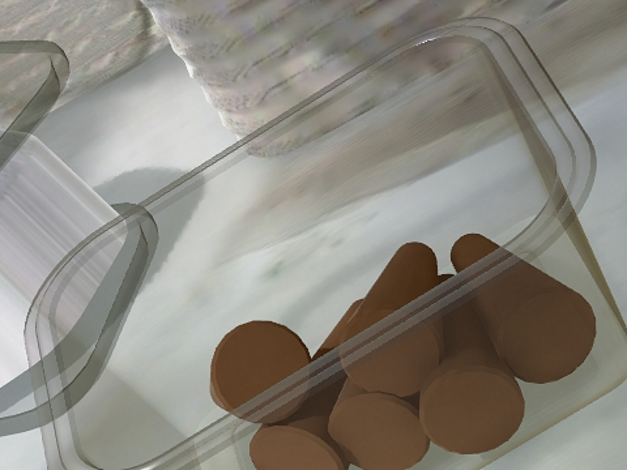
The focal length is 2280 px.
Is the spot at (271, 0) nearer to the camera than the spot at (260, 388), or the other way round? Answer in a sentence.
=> Between the spot at (271, 0) and the spot at (260, 388), the nearer to the camera turns out to be the spot at (260, 388).
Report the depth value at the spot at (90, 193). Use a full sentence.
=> The distance between the camera and the spot at (90, 193) comes out to 46.9 cm.
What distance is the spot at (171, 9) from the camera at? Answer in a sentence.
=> In camera coordinates, the spot at (171, 9) has a depth of 45.3 cm.
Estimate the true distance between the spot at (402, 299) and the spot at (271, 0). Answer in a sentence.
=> The real-world distance between the spot at (402, 299) and the spot at (271, 0) is approximately 10.2 cm.
